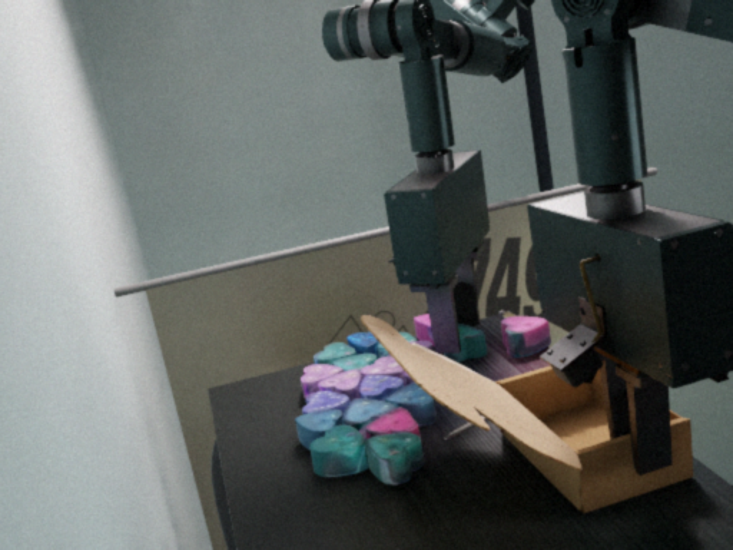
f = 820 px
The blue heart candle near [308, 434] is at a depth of 26.3 inches.
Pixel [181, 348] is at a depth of 36.2 inches.
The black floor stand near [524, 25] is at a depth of 54.0 inches.
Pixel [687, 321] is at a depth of 17.1 inches.
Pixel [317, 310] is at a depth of 37.3 inches.
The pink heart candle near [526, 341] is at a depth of 30.4 inches.
